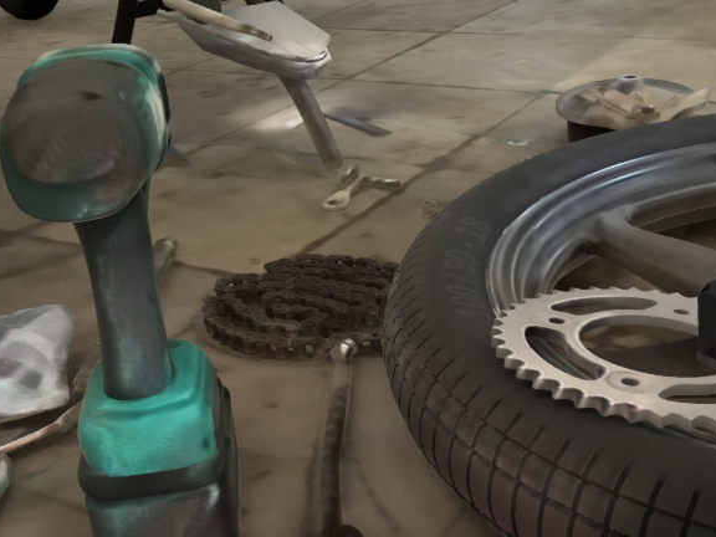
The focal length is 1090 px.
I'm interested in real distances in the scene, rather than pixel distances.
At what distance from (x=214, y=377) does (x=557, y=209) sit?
30.0cm

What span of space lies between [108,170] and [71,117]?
2.6 centimetres

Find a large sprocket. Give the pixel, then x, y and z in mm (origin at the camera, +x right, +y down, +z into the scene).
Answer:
(645, 393), at (130, 57, 493)

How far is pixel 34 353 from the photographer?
2.390ft

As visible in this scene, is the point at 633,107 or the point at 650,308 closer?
the point at 650,308

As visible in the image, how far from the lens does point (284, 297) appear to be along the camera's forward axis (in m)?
0.80

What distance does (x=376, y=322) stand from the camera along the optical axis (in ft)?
2.53

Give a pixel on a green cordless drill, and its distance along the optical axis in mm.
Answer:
[82,143], 446 mm

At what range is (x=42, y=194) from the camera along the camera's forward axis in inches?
17.97

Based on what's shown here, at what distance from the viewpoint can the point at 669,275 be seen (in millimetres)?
701

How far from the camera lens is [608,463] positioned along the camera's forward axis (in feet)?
1.51

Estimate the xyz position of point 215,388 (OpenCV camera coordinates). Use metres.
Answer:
(-0.073, 0.062, 0.567)

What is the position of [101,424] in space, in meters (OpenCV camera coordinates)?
(-0.121, 0.073, 0.518)

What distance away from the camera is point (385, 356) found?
0.63 meters

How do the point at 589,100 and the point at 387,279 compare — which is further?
the point at 589,100

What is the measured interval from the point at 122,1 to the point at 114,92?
0.95 m

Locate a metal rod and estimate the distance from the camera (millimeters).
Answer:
(331, 474), 590 millimeters

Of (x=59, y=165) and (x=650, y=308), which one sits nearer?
(x=59, y=165)

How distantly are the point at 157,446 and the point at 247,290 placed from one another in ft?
1.00

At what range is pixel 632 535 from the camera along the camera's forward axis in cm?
44.4
